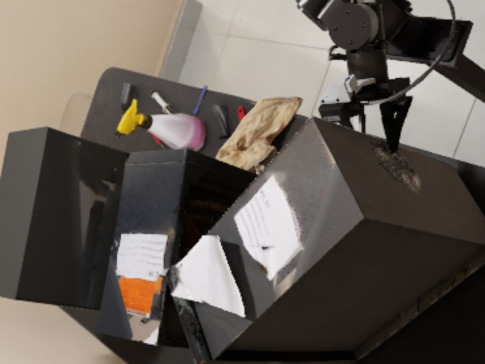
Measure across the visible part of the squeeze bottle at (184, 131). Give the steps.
True span ~ 14.0 cm
Edges: (148, 129), (206, 133)
Span in the image = sqrt((206 - 148)**2 + (133 - 129)**2) = 58 px
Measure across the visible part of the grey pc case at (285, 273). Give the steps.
True span ~ 49.1 cm
Edges: (189, 346), (440, 159)
Span in the image = sqrt((440 - 189)**2 + (346 - 159)**2) = 313 px
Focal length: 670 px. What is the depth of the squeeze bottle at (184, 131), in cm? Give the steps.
Distance = focal length * true span / span in the image = 670 * 14.0 / 58 = 161.7 cm
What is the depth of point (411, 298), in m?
1.141
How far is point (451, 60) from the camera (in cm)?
118.5
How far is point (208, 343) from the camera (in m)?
1.015
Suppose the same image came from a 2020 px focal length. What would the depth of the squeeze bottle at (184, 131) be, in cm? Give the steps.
Distance = focal length * true span / span in the image = 2020 * 14.0 / 58 = 487.6 cm
